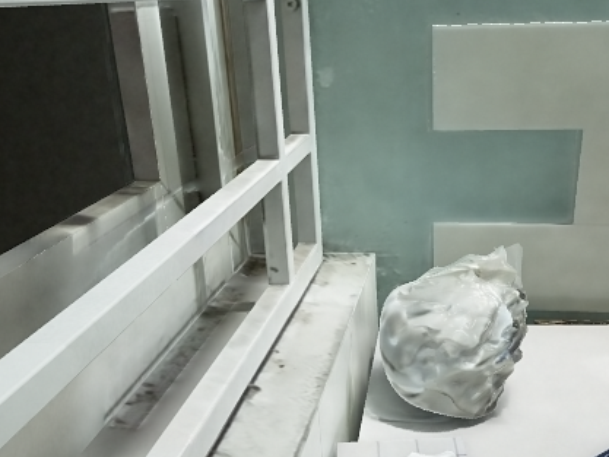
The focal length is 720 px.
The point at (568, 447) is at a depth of fifty-three centimetres.
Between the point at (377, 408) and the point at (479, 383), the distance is ten centimetres.
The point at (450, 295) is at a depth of fifty-nine centimetres.
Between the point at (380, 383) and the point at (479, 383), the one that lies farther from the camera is the point at (380, 383).
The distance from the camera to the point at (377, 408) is sixty-one centimetres.
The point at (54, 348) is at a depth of thirty-one centimetres.
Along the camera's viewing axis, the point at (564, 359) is sixty-six centimetres out.
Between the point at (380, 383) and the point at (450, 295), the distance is twelve centimetres.
